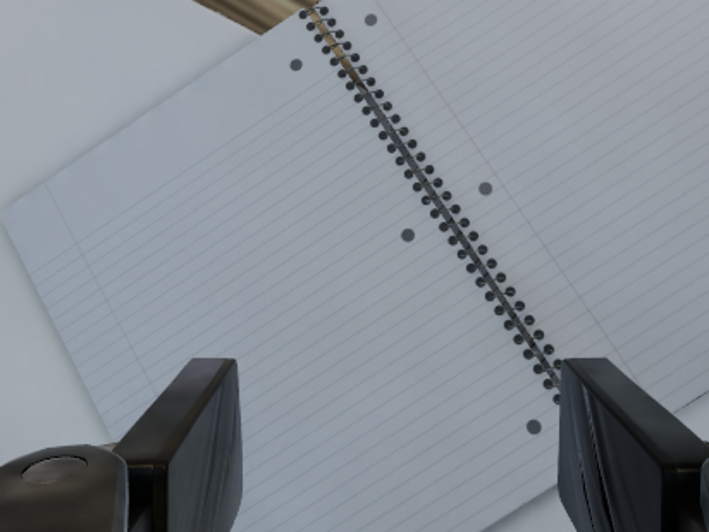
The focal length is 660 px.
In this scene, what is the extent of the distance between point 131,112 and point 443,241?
18.8 cm

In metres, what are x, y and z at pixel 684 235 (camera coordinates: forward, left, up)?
(0.308, -0.157, 0.015)

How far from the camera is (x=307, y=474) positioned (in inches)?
12.97

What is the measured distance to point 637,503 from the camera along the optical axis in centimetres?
7.2

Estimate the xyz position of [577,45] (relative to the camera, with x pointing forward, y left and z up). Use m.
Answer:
(0.324, -0.113, 0.111)

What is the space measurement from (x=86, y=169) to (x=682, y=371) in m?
0.318

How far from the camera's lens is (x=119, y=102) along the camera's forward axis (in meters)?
0.371

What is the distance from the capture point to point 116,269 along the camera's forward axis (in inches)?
14.01

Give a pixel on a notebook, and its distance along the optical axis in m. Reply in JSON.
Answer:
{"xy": [625, 109], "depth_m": 0.317}

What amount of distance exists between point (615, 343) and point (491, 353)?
0.058 metres

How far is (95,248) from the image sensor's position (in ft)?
1.178

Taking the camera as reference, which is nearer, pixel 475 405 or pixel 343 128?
pixel 475 405

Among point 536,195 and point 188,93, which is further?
point 188,93

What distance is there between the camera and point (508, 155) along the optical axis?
325 millimetres

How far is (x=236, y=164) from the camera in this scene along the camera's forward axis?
34.8cm

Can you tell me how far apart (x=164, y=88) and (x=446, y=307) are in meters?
0.196

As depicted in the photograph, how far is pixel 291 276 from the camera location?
0.338 meters
